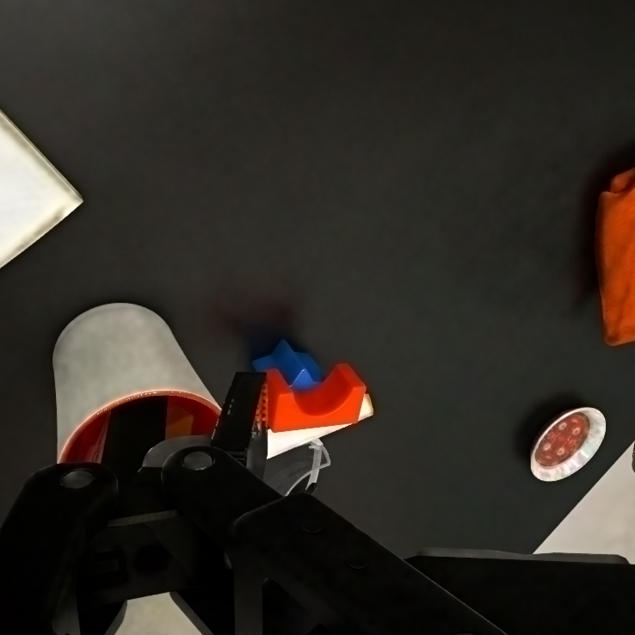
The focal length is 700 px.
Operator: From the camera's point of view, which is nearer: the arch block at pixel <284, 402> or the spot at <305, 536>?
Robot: spot at <305, 536>
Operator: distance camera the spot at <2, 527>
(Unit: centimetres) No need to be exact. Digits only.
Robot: 10
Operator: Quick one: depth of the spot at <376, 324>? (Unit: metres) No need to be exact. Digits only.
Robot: 0.52
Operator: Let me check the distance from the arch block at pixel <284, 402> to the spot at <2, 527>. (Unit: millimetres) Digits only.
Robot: 329
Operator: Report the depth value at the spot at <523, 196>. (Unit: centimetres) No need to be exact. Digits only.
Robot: 51
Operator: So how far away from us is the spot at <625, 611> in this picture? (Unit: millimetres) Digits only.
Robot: 88
